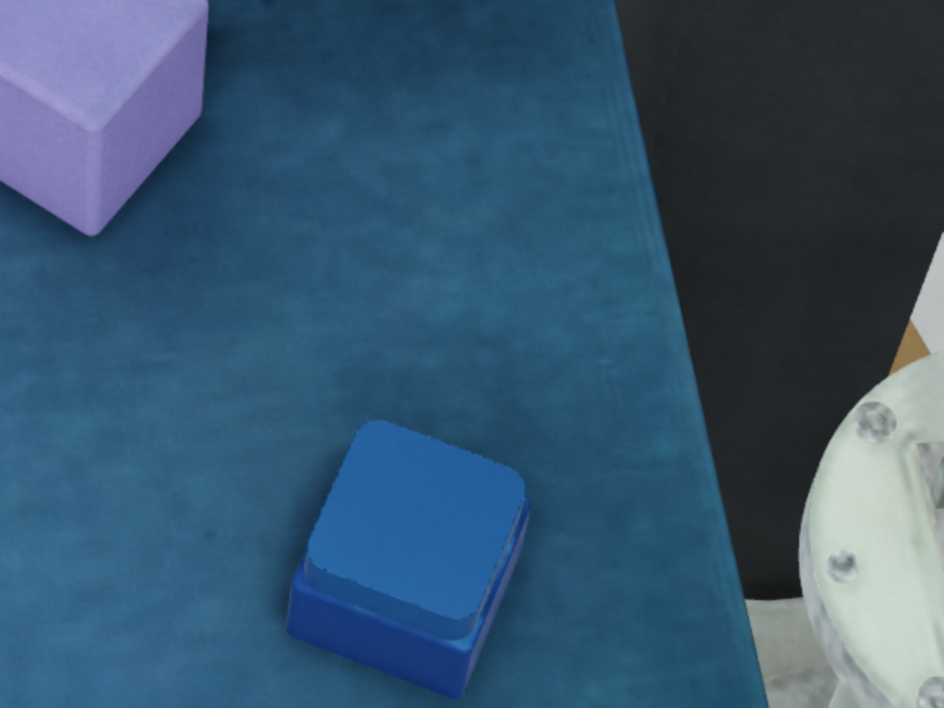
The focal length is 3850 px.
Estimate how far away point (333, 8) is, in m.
1.47
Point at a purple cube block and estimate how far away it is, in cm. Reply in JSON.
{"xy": [42, 55], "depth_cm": 135.8}
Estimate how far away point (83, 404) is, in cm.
137.0
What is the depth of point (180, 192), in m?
1.42
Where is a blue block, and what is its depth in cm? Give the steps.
Location: (404, 590)
Opposite edges: (366, 666), (454, 446)
Span in the image = √((454 - 366)² + (666 - 446)²) = 237 px
True span ≈ 8.2 cm
Depth = focal length × true span / span in the image = 3850 × 8.2 / 237 = 133.2 cm
